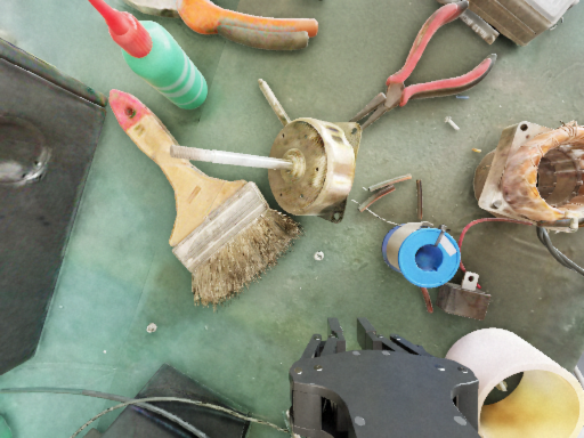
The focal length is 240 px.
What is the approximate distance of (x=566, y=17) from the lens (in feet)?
0.691

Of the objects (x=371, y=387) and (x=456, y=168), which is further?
(x=456, y=168)

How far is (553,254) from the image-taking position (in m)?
0.172

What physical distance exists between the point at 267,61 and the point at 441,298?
278mm

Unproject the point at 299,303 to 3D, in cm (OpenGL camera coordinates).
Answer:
(0.7, -8.5, -23.7)

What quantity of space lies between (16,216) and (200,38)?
0.708ft

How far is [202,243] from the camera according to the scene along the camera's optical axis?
21.5 cm

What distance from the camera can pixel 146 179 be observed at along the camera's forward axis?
0.764 ft

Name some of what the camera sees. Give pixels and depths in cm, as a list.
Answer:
- grey cable [121, 399]: 19.5 cm
- orange pliers [298, 31]: 20.4 cm
- wide paint brush [213, 219]: 21.3 cm
- round metal motor [335, 164]: 15.5 cm
- green bottle [177, 82]: 18.1 cm

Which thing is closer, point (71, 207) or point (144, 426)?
point (144, 426)

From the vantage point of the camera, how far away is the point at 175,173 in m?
0.215

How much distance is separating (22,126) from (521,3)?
1.241 ft

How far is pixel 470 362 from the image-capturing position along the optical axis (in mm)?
209

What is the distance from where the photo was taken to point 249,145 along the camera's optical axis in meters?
0.227

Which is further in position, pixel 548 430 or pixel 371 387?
pixel 548 430

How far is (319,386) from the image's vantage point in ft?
0.341

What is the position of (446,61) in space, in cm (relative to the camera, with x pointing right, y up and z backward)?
(14.2, 14.5, -21.6)

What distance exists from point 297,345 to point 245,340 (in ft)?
0.173
